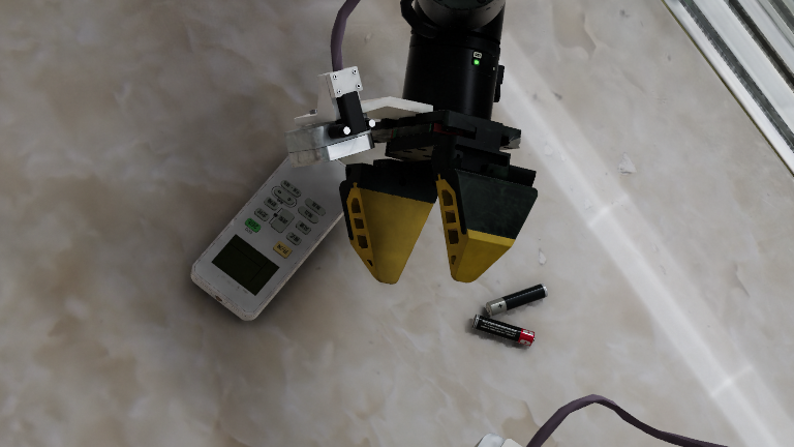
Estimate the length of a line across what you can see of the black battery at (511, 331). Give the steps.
Real span ≈ 4.3 cm
Edges: (473, 320), (534, 339)
Span in the image = √((534 − 473)² + (339 − 320)²) = 64 px
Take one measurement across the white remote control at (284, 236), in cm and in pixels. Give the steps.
Real span ≈ 5.5 cm
Edges: (246, 203), (308, 256)
Span in the image = √((308 − 246)² + (256 − 203)²) = 82 px
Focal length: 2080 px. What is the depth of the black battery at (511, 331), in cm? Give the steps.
Distance from the camera = focal length × real span ÷ span in the image = 2080 × 4.3 ÷ 64 = 139.8 cm
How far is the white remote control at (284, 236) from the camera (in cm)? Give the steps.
Distance from the camera = focal length × real span ÷ span in the image = 2080 × 5.5 ÷ 82 = 139.5 cm
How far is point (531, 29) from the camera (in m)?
1.501
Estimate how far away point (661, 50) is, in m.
1.511
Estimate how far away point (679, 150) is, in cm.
148.1
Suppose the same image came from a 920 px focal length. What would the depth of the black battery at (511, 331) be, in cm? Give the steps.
Distance from the camera = focal length × real span ÷ span in the image = 920 × 4.3 ÷ 64 = 61.8 cm
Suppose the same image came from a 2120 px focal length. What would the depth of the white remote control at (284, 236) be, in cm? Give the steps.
Distance from the camera = focal length × real span ÷ span in the image = 2120 × 5.5 ÷ 82 = 142.2 cm
